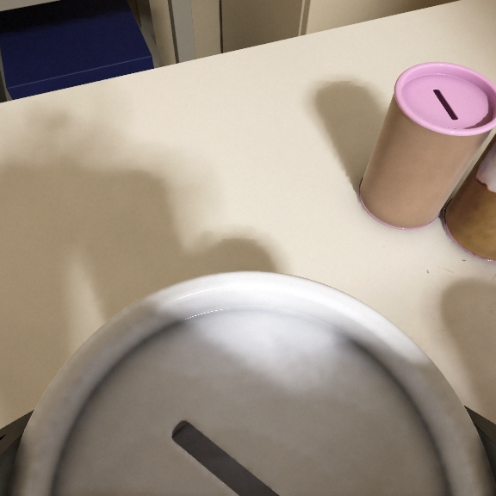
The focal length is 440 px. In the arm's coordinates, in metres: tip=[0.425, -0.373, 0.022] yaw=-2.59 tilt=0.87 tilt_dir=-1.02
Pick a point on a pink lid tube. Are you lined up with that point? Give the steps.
Pink lid tube: pixel (405, 169)
Where the gripper would land if lowered straight down: (245, 480)
Gap right in the picture ≈ 0.117 m
Gap up in the picture ≈ 0.206 m
Picture right, in the arm's axes = (cos(yaw), sin(yaw)) = (cos(-2.59), sin(-2.59)) = (-0.852, -0.524)
Picture up, in the arm's axes = (-sin(yaw), cos(yaw)) = (0.524, -0.852)
Move = gap right * picture right + gap up * picture up = 0.117 * (-0.852, -0.524) + 0.206 * (0.524, -0.852) = (0.008, -0.237) m
Target = tip + move = (0.425, -0.373) + (0.008, -0.237) = (0.433, -0.610) m
Distance to move = sqrt(0.008^2 + (-0.237)^2) = 0.237 m
Lined up (within 0.02 m)? 0.237 >= 0.02, so no
